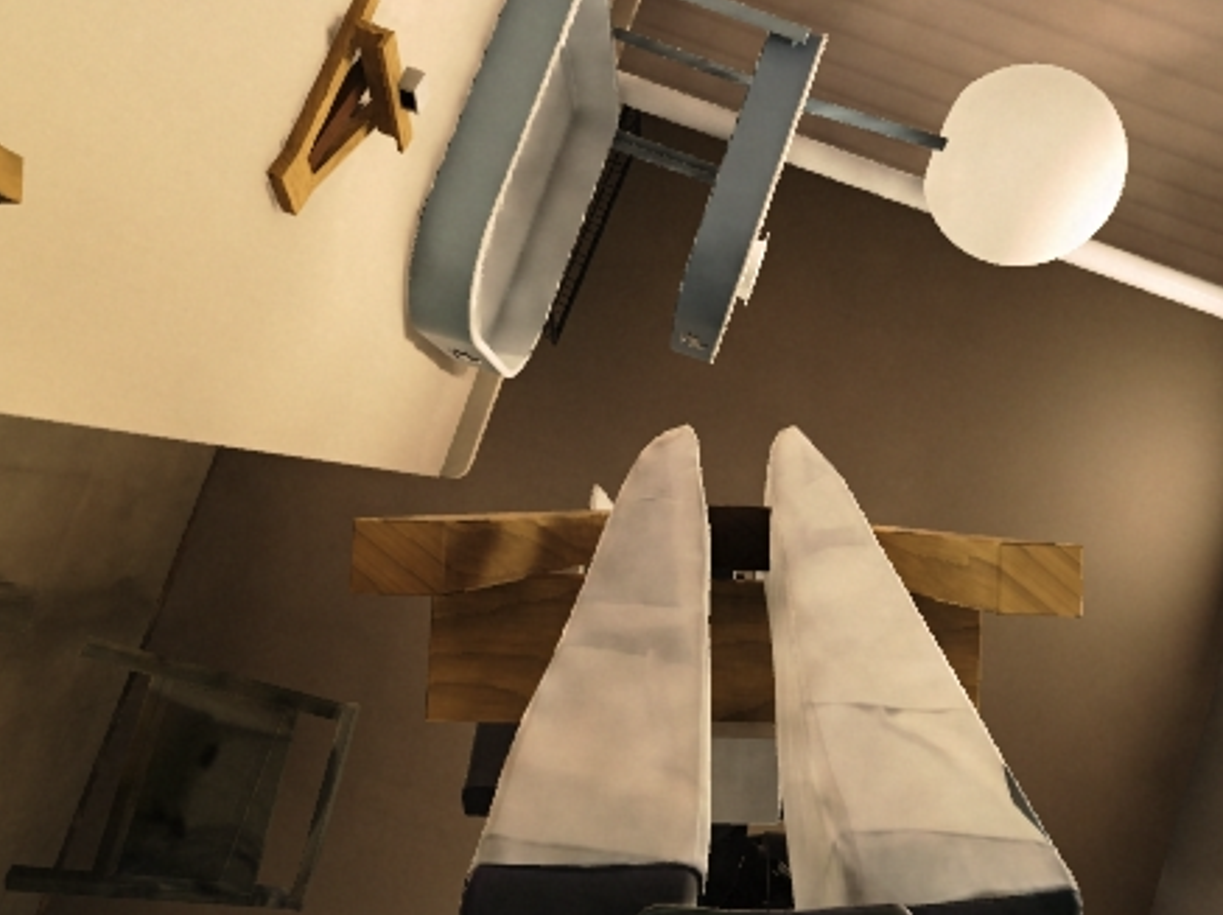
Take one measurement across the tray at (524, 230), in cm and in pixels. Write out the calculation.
True span ~ 35.2 cm
Edges: (485, 357), (612, 14)
Span in the image = sqrt((612 - 485)**2 + (357 - 14)**2) = 366 px
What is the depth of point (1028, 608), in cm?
11.2
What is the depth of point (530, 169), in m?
0.961
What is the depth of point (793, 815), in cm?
9.1
